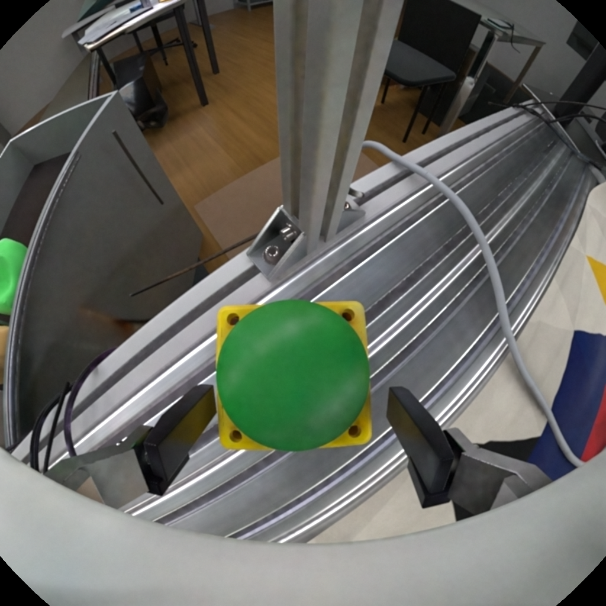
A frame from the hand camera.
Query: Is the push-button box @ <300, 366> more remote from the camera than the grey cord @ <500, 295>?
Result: No.
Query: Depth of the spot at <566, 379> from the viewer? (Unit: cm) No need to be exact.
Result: Estimated at 18 centimeters.
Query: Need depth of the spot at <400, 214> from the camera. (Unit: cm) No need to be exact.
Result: Roughly 22 centimeters from the viewpoint.
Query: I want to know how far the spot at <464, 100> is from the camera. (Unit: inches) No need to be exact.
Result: It's roughly 36 inches from the lens.
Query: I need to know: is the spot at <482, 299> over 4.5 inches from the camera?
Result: Yes.
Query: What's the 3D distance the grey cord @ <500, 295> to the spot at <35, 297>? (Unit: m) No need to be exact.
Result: Around 0.59 meters.
